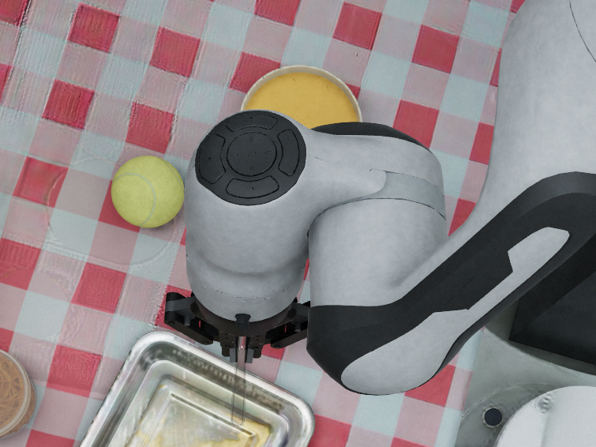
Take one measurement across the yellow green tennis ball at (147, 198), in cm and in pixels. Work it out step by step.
Real span: about 6.5 cm
Edges: (147, 155), (147, 227)
Span in pixels = 227 - 155 = 72 px
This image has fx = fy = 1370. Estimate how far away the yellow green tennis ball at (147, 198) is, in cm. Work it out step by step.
Depth = focal length * real span / span in pixels = 1370 * 6.5 / 72 = 123.7 cm
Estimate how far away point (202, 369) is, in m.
1.277
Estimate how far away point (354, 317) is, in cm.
87.2
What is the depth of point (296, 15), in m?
1.355
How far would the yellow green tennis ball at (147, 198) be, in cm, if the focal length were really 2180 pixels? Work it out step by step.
Depth = focal length * real span / span in pixels = 2180 * 6.5 / 72 = 196.8 cm
